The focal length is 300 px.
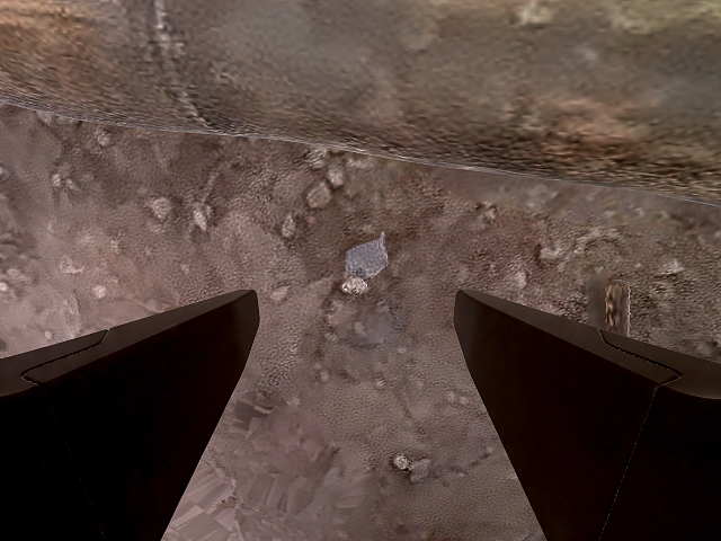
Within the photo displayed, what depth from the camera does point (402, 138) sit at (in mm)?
81

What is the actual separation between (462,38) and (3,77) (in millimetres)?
127

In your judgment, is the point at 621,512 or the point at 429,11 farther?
the point at 429,11

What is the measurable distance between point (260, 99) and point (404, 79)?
38 mm

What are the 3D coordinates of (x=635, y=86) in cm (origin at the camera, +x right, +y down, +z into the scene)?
(5.6, -3.8, 6.2)

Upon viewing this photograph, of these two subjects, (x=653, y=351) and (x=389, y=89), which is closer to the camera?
(x=653, y=351)

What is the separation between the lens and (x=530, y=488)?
52 millimetres

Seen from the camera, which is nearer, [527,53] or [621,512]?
[621,512]

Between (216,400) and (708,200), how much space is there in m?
0.134

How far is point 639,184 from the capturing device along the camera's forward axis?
81 millimetres

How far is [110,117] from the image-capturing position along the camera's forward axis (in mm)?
96

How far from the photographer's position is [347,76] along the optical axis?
7.1cm

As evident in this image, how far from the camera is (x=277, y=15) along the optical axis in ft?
0.224

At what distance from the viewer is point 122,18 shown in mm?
74

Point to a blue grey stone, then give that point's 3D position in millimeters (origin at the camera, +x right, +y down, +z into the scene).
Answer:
(361, 265), at (0, -2, 148)

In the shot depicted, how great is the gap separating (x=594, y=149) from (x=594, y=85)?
0.015 metres

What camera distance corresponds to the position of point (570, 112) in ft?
0.219

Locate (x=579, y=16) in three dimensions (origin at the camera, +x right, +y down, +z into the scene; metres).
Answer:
(0.044, -0.051, 0.060)
